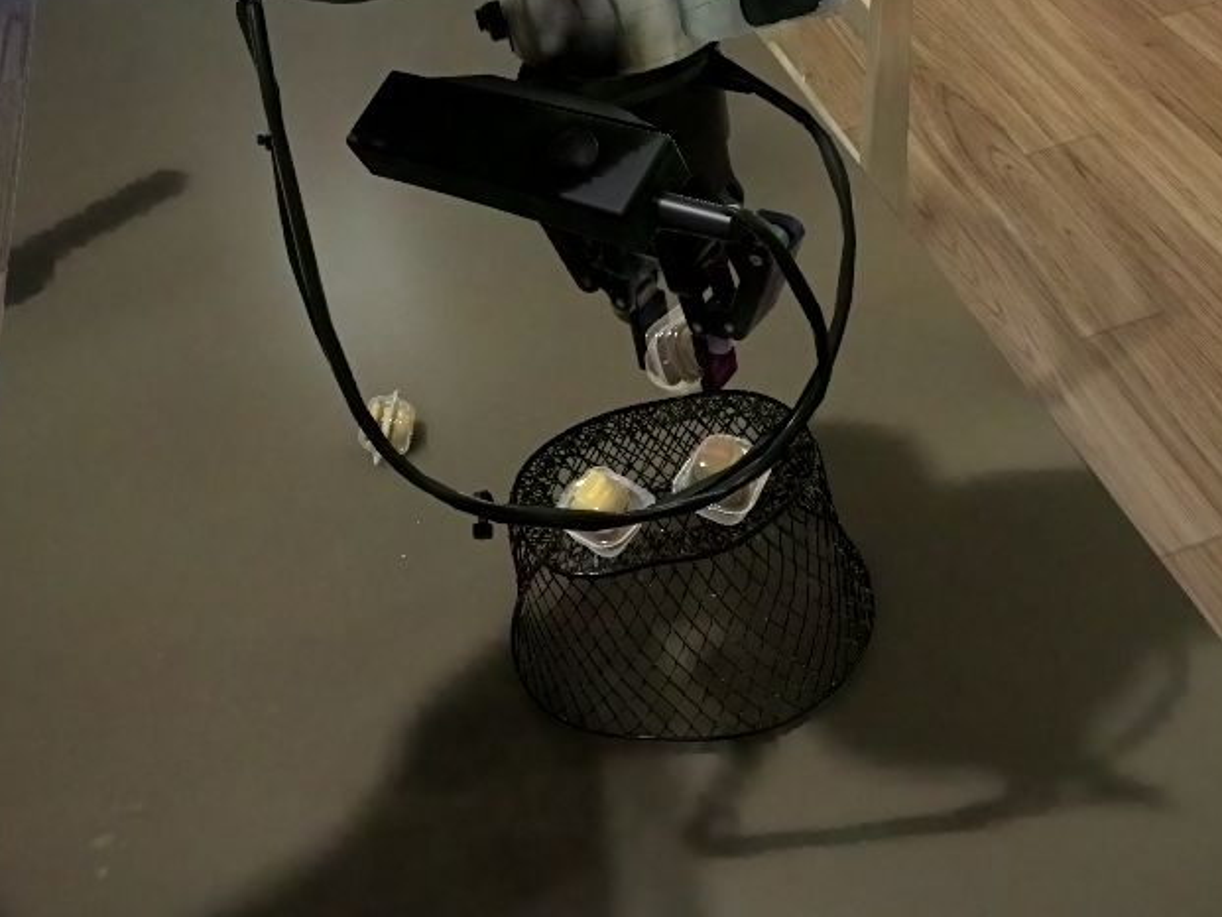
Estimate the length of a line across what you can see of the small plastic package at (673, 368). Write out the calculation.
Real size ≈ 3.9 cm
Opposite edges: (659, 318), (682, 397)
Apparent size = √((682 − 659)² + (397 − 318)²) = 82 px
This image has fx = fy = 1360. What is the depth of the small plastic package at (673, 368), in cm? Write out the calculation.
Depth = focal length × real size / apparent size = 1360 × 3.9 / 82 = 64.7 cm
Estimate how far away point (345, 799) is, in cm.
68.8
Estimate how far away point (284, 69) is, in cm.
125.3
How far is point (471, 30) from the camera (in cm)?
125.7
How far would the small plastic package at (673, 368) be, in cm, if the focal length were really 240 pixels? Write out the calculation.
Depth = focal length × real size / apparent size = 240 × 3.9 / 82 = 11.4 cm
